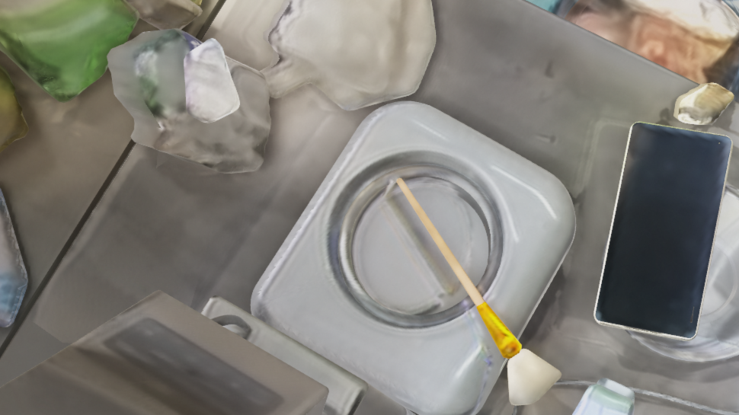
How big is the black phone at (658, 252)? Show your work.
True size ≈ 16.3 cm
Edges: (643, 333), (682, 128)
Size in the image = sqrt((682 - 643)^2 + (333 - 128)^2) = 209 px
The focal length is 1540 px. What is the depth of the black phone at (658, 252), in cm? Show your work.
Distance from the camera = focal length * true size / size in the image = 1540 * 16.3 / 209 = 120.1 cm
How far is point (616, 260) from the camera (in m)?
1.179
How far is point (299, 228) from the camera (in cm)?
122.6
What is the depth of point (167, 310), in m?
0.972
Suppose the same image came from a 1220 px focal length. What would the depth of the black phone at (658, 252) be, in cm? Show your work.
Distance from the camera = focal length * true size / size in the image = 1220 * 16.3 / 209 = 95.1 cm
